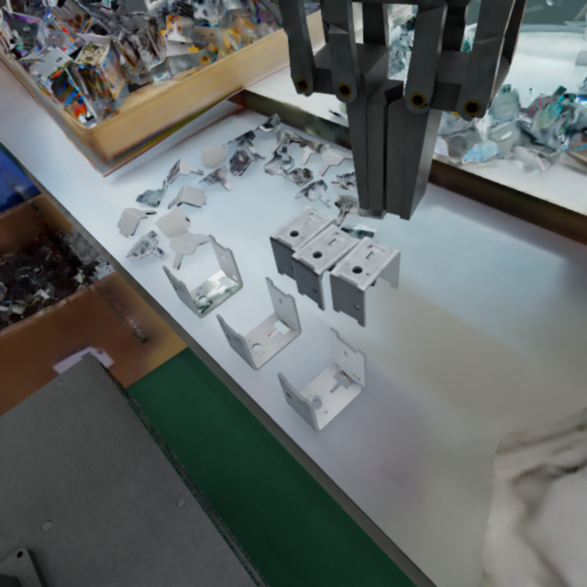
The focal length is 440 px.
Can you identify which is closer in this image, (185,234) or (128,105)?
(185,234)

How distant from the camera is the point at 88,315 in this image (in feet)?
2.99

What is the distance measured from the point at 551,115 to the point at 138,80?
1.177 feet

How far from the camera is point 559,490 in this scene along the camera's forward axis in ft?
0.53

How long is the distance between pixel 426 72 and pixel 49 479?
0.61 meters

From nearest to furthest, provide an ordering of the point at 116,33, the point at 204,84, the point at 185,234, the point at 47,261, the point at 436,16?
the point at 436,16 → the point at 185,234 → the point at 204,84 → the point at 116,33 → the point at 47,261

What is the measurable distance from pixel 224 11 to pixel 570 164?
0.32 metres

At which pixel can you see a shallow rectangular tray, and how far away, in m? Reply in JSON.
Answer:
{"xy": [178, 103], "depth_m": 0.361}

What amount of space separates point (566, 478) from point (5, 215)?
125.6cm

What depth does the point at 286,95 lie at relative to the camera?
376 millimetres

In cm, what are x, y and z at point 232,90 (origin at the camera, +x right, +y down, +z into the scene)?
(-5.4, -18.0, 38.7)

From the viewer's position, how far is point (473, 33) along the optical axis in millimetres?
390

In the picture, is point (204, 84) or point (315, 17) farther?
point (315, 17)

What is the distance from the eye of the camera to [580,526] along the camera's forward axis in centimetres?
15.2

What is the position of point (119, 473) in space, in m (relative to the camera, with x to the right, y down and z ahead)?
(-0.215, 0.223, 0.541)

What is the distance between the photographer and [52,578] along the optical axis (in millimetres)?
478

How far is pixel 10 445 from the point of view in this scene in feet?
1.92

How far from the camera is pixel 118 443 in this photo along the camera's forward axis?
566mm
